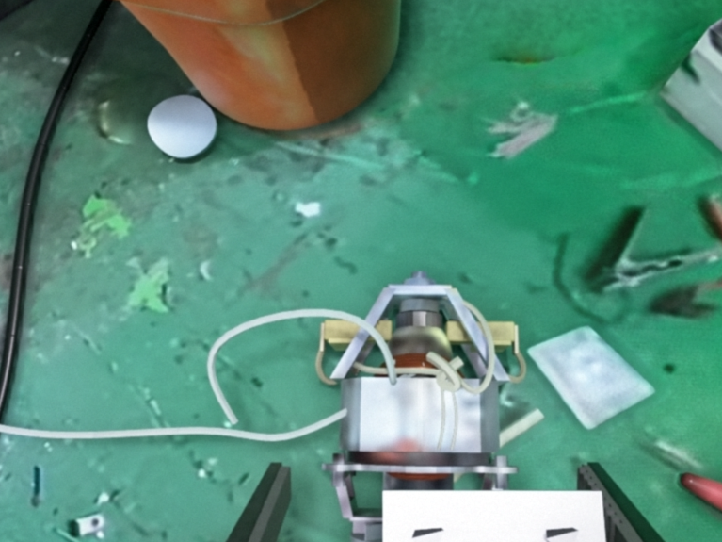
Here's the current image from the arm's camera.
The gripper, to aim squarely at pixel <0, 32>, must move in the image up.
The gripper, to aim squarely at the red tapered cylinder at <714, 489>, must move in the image down.
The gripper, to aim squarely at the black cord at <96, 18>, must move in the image up.
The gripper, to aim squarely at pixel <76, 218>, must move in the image up.
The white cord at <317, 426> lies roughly 82 millimetres from the fingertips.
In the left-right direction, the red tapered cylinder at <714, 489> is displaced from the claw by 141 millimetres right.
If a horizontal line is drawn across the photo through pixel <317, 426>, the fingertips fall below it.
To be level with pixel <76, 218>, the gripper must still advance 156 millimetres.
